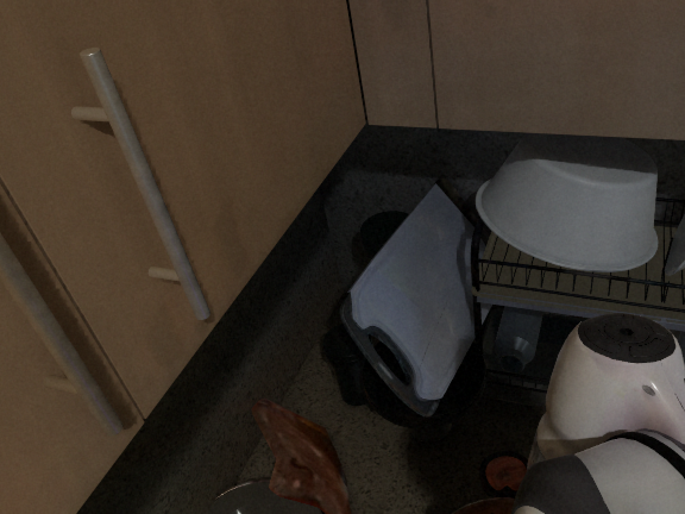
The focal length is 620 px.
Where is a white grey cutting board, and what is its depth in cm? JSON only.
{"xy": [423, 259], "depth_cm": 103.1}
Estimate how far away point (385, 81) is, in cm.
74.9
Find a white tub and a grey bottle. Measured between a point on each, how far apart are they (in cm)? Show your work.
White tub: at (577, 177), depth: about 85.5 cm
Grey bottle: at (521, 338), depth: about 102.8 cm
Offset across the image: about 25.0 cm
Depth offset = 102.8 - 85.5 = 17.3 cm
Total distance = sqrt(offset across the image^2 + depth offset^2) = sqrt(25.0^2 + 17.3^2) = 30.4 cm
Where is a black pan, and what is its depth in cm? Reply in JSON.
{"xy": [470, 373], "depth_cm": 101.1}
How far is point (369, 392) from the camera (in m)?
1.001
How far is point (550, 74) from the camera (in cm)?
68.1
